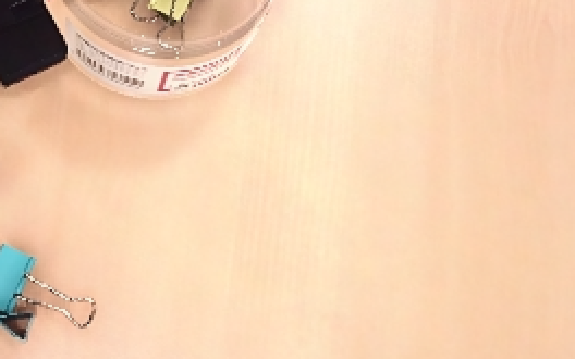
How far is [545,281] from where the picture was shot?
17.61 inches

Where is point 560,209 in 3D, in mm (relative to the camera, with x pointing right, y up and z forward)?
(134, -15, 458)

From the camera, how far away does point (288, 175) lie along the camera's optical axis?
427 millimetres

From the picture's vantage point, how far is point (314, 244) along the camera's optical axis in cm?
42.3

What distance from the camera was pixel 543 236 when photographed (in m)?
0.45

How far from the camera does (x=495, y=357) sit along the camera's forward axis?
432 mm

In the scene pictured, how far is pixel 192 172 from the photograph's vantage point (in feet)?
1.37

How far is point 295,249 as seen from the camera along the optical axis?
1.379 feet

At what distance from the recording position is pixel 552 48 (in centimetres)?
47.8

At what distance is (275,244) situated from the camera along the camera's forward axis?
16.48 inches
